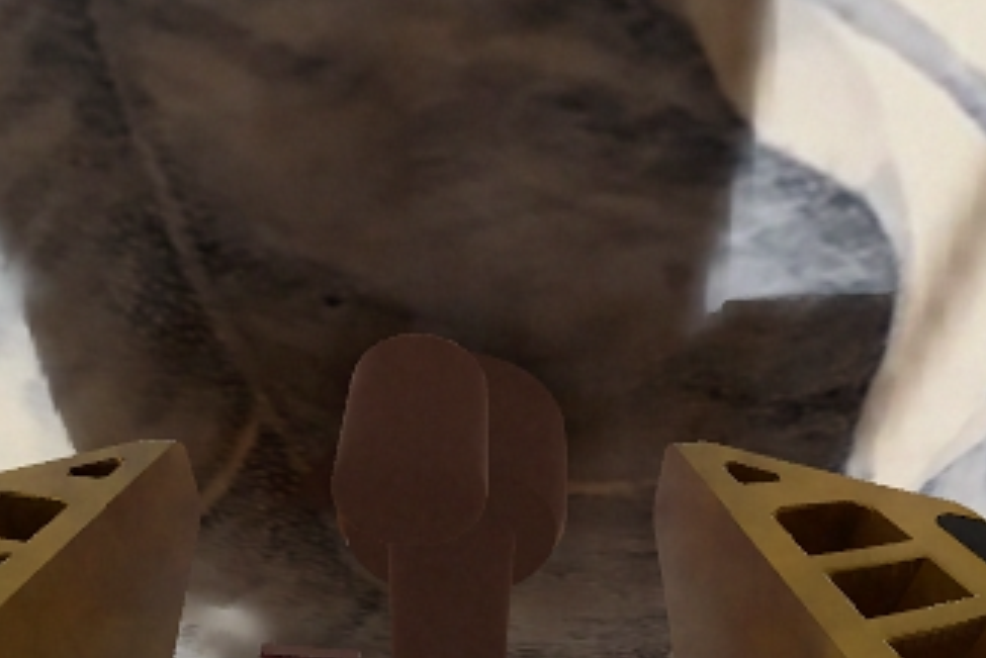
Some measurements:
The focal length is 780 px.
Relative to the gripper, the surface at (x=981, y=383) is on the right.
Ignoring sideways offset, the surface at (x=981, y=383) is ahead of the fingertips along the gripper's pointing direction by 0.6 in.
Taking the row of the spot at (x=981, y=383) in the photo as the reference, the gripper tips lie below it.
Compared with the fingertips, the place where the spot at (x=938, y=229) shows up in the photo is higher.
